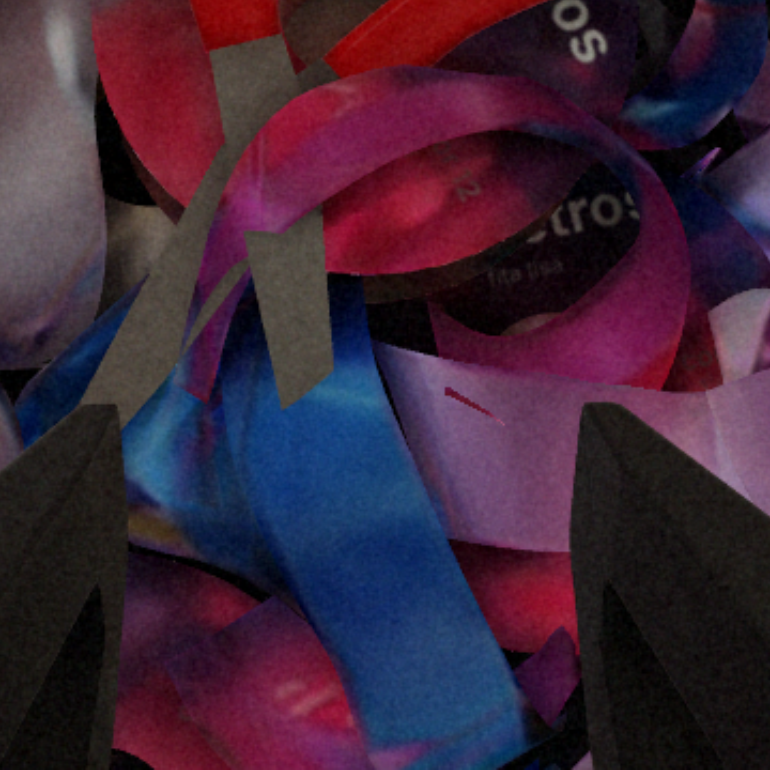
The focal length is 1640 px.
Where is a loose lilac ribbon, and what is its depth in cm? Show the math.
Pixel: (507, 418)
Endpoints: (500, 547), (681, 222)
Apparent size = √((681 - 500)² + (547 - 222)²) = 372 px
Physical size ≈ 7.0 cm
Depth = focal length × physical size / apparent size = 1640 × 7.0 / 372 = 30.9 cm
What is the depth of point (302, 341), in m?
0.304
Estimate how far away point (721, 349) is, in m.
0.327
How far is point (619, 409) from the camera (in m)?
0.123
